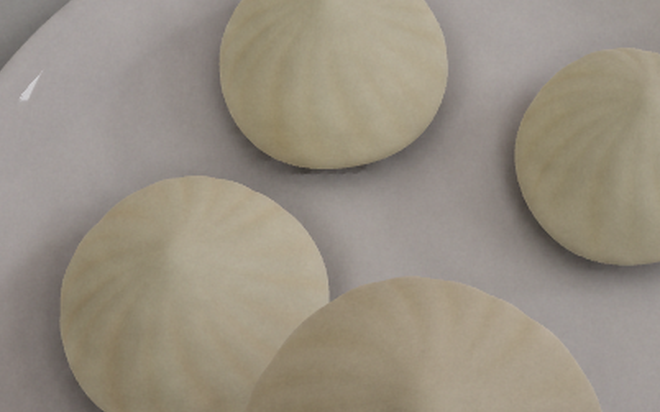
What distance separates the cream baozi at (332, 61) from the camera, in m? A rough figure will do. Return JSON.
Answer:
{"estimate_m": 0.33}
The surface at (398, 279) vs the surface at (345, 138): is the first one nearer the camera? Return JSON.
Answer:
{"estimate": true}
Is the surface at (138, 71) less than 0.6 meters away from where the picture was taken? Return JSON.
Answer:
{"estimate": true}
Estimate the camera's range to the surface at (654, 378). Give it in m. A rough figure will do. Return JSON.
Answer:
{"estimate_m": 0.31}
